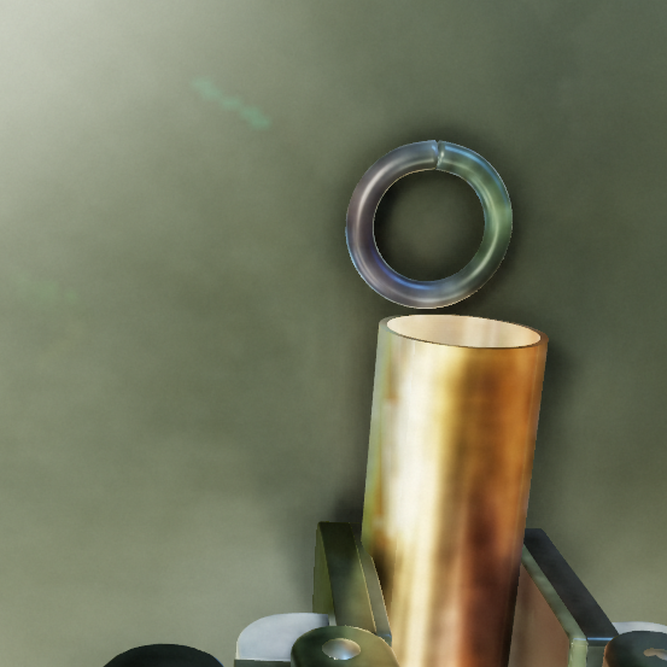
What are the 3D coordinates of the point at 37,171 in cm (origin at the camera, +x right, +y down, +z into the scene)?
(-4.2, -2.3, 15.4)

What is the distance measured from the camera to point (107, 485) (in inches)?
6.50

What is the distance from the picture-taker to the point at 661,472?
0.172m

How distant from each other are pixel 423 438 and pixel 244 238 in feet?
0.132

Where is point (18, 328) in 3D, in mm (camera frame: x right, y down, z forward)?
(-47, -1, 159)

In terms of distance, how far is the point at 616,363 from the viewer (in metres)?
0.168

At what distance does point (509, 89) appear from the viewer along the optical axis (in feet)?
0.516

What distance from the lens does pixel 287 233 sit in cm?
15.9

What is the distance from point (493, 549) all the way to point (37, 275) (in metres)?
0.076

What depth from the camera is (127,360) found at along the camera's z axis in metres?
0.161

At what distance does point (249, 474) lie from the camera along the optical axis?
16.7 cm

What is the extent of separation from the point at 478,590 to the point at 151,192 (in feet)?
0.237

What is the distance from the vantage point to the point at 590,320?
16.6 cm

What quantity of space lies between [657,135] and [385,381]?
54 mm

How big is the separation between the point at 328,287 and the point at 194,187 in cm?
2.4

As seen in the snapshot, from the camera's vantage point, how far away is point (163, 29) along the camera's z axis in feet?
0.496

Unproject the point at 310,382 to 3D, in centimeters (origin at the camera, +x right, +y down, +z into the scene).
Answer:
(-0.4, 0.8, 16.4)
